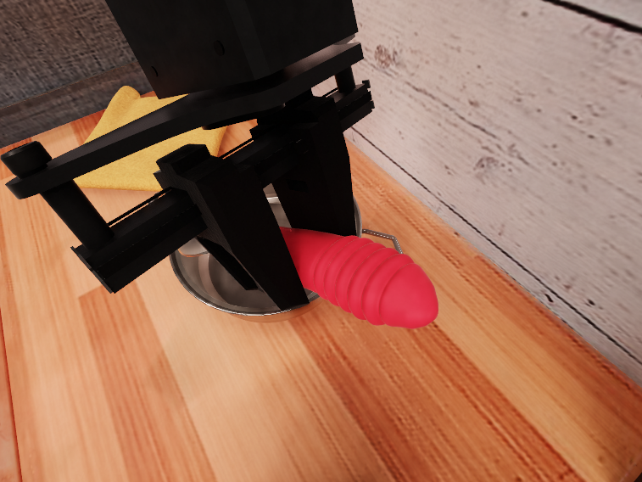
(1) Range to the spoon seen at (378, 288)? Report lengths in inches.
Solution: 3.2
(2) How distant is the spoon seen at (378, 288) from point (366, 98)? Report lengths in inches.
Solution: 2.8
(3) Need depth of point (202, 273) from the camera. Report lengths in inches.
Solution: 7.6
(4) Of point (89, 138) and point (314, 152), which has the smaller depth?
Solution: point (314, 152)
